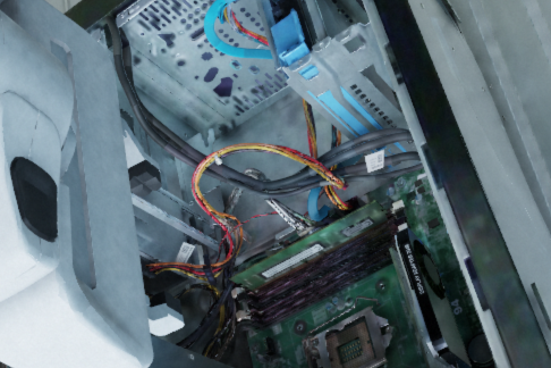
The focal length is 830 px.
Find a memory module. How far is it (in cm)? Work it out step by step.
Position in the image: (277, 261)
Edge pixels: (240, 285), (385, 209)
Span in the image = sqrt((385 - 240)**2 + (285 - 209)**2) = 164 px
Physical span ~ 13.2 cm
Depth = focal length * physical span / span in the image = 830 * 13.2 / 164 = 66.8 cm
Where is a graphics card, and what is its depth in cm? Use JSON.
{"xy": [435, 328], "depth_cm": 50.3}
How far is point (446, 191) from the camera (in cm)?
42.9
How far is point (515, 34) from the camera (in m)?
0.648
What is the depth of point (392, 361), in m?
0.595
